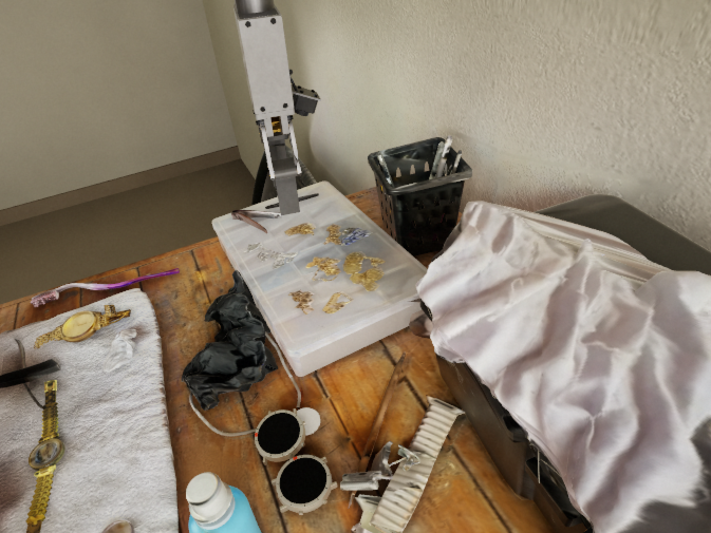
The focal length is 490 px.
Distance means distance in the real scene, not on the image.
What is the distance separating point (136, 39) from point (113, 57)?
0.127 meters

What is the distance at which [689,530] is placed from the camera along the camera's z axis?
0.209m

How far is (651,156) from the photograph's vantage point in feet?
1.351

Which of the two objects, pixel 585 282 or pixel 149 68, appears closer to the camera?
pixel 585 282

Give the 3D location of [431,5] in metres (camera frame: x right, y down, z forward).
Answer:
(0.096, -0.330, 0.618)

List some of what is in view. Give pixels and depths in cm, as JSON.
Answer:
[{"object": "gold watch", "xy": [47, 444], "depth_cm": 43.6}, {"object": "toothbrush", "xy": [37, 301], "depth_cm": 62.7}, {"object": "clear organiser box", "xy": [318, 347], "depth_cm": 48.4}, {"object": "white towel", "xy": [86, 491], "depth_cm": 40.6}]

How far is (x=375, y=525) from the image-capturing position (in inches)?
14.70

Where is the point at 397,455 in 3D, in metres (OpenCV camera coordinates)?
(0.036, 0.163, 0.426)

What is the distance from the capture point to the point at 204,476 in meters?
0.311

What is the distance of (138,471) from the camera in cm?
41.3

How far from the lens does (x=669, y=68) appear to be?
1.230ft

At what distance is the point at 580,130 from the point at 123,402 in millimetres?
510

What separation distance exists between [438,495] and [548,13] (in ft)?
1.441

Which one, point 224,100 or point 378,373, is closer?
point 378,373

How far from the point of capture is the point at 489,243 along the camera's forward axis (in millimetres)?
349

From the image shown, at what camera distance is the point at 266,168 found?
1.287 metres

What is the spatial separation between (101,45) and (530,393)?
2329mm

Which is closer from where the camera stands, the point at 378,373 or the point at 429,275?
the point at 429,275
